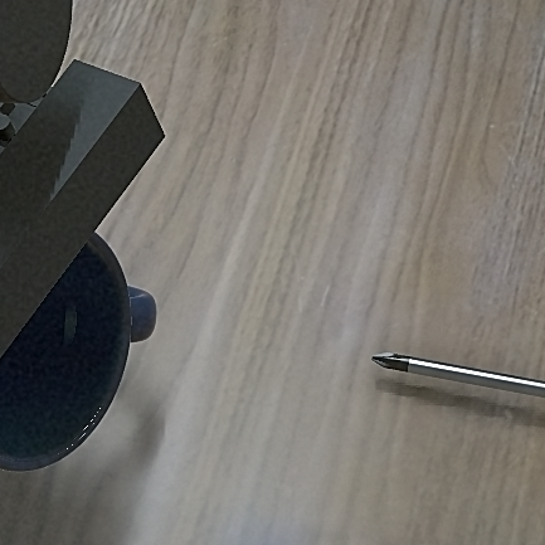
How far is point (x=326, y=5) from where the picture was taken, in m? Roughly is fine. About 1.01 m.
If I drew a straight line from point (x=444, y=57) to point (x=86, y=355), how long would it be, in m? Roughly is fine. approx 0.25 m
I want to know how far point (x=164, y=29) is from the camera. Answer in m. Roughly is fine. The depth is 1.00 m.
